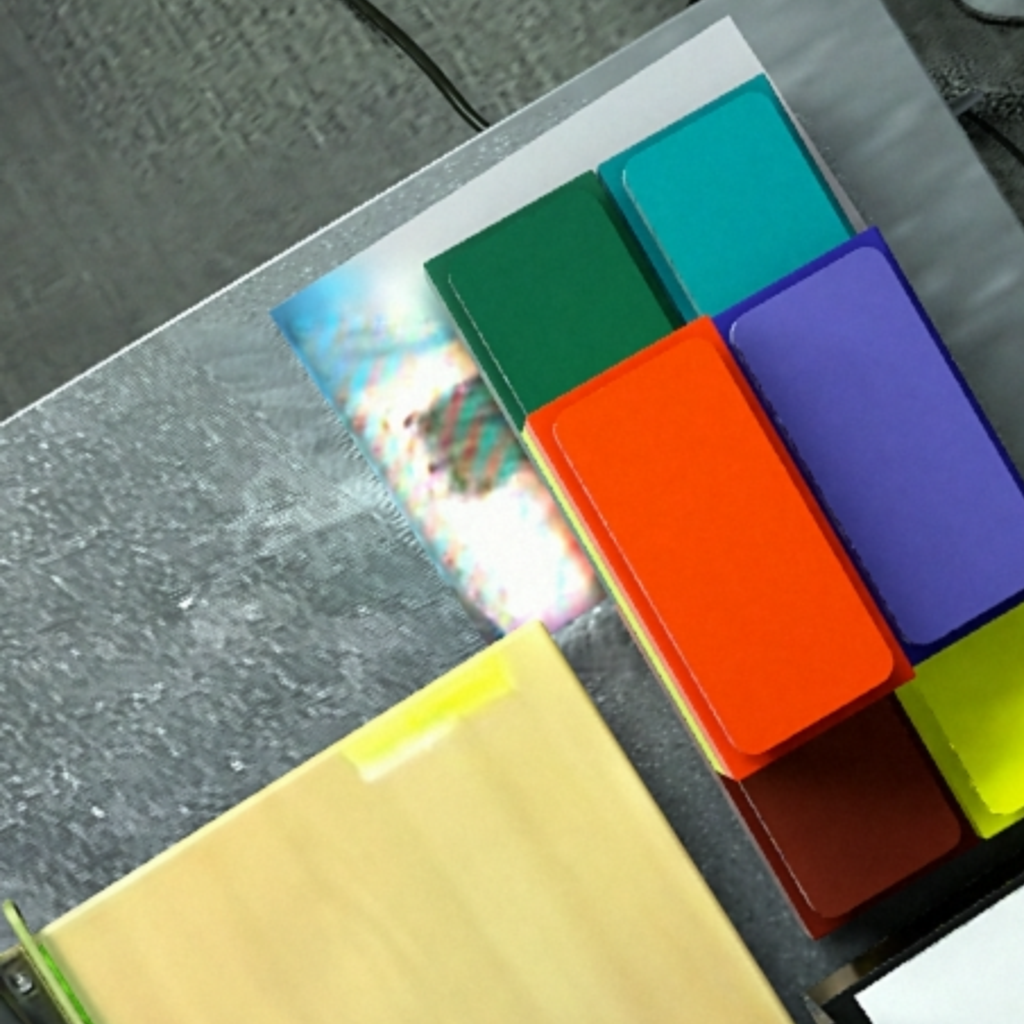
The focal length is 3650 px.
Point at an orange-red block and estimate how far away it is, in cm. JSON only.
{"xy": [751, 649], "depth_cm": 162.4}
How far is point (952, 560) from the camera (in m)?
1.701
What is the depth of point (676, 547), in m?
1.623
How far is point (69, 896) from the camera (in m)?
1.794
